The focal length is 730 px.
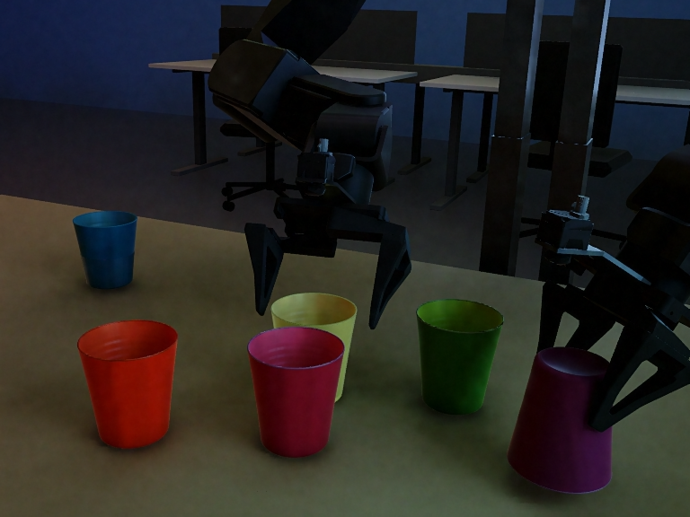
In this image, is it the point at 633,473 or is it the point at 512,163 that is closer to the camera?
the point at 633,473

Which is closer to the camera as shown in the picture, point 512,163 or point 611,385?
point 611,385

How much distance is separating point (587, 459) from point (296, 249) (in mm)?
323

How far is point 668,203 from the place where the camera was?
517 millimetres

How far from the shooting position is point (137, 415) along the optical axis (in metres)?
0.566

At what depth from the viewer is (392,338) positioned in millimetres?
796

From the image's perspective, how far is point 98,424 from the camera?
580 mm

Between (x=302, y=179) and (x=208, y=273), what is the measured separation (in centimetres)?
42.6

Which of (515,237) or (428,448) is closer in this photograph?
(428,448)

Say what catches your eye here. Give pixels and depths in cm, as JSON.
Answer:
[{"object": "pink plastic cup", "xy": [296, 410], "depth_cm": 55.3}, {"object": "green plastic cup", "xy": [446, 366], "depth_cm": 62.5}, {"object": "purple plastic cup", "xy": [559, 399], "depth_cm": 50.5}, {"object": "red plastic cup", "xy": [121, 354], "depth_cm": 61.3}, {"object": "blue cup", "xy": [103, 240], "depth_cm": 87.6}]

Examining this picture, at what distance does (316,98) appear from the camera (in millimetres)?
775

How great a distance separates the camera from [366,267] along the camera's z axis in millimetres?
1023

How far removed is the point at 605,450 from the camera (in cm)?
51.6

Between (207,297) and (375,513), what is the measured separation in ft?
1.457

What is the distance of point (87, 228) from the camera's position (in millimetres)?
870

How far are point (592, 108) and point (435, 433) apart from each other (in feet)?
2.108

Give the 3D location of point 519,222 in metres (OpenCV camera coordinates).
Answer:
(0.285, -0.059, 1.188)

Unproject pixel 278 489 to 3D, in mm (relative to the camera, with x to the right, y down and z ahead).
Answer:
(-49, 170, 537)
